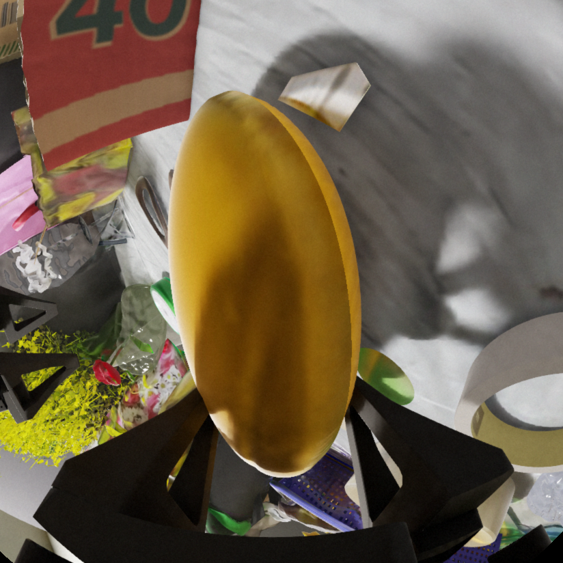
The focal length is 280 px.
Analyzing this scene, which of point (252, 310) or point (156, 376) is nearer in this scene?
point (252, 310)

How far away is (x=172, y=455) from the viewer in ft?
0.190

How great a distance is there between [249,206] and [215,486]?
348 mm

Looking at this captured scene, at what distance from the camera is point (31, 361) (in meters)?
0.146

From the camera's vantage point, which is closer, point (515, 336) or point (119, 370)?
point (515, 336)

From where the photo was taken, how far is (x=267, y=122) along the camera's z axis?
0.162 ft

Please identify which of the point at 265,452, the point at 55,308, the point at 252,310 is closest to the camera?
the point at 252,310

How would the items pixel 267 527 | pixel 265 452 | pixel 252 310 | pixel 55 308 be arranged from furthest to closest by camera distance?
pixel 267 527 > pixel 55 308 > pixel 265 452 > pixel 252 310

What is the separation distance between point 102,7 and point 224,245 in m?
0.124

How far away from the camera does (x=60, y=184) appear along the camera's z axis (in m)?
0.183

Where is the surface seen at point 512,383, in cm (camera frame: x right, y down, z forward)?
(8.4, 3.9, 7.1)

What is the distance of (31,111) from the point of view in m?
0.065

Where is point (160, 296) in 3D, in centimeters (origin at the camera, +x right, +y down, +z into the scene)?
(-14.3, 2.0, 30.5)

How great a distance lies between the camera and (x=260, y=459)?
7.4cm

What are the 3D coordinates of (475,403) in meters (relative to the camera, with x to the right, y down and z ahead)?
(0.080, 0.052, 0.087)

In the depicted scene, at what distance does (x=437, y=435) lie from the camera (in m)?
0.054

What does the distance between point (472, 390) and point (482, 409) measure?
42 mm

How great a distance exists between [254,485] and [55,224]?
38.3 cm

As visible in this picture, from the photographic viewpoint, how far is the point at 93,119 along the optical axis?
9.4 centimetres

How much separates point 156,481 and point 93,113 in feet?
0.478

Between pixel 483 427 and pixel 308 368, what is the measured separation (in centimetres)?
12.8

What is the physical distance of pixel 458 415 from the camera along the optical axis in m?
0.097

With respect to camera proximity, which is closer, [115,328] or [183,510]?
[183,510]
